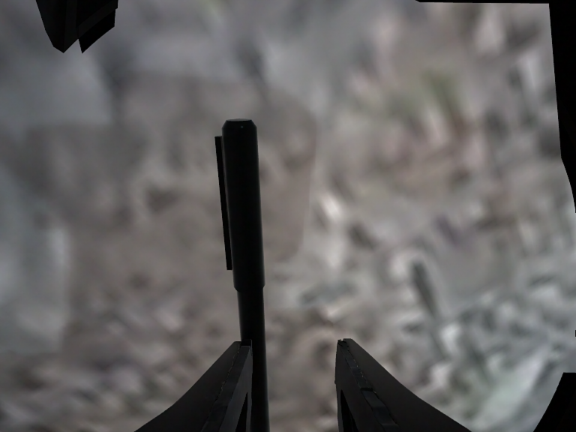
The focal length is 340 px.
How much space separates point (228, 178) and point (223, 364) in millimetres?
44

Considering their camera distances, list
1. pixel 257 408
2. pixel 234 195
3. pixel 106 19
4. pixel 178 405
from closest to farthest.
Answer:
pixel 106 19 < pixel 178 405 < pixel 234 195 < pixel 257 408

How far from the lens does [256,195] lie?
83 millimetres

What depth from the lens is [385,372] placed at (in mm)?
73

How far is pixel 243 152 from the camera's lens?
78 mm

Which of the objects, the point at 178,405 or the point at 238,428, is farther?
the point at 238,428

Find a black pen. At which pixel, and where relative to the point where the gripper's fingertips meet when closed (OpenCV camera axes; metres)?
[239,183], offset (-0.013, -0.049, -0.018)

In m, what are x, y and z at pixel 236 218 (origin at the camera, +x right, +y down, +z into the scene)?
(-0.013, 0.001, 0.084)

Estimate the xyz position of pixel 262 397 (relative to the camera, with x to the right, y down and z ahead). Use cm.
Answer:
(-0.8, 5.7, 10.6)

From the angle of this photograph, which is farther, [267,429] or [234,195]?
[267,429]

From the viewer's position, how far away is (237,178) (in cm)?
8.0

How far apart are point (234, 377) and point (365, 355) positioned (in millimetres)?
33

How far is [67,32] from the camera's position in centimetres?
1.4

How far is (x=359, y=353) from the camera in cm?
8.5

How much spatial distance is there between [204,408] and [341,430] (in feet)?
0.145

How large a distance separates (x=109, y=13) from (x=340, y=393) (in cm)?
9.5

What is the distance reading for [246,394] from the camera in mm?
86

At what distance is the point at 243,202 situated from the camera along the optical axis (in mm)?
82
